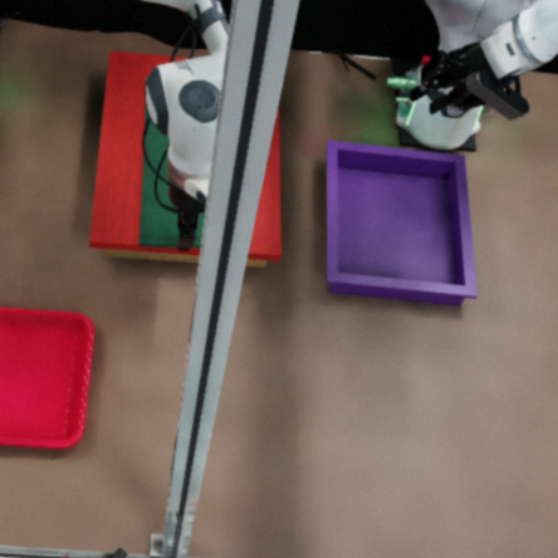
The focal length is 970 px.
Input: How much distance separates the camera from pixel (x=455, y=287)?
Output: It's 1.88 m away.
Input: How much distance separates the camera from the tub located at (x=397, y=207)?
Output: It's 2.04 m away.
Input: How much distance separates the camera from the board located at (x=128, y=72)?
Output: It's 2.05 m away.
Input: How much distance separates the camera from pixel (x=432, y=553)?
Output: It's 1.64 m away.
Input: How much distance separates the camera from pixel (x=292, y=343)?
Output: It's 1.83 m away.
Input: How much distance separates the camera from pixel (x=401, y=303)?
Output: It's 1.91 m away.
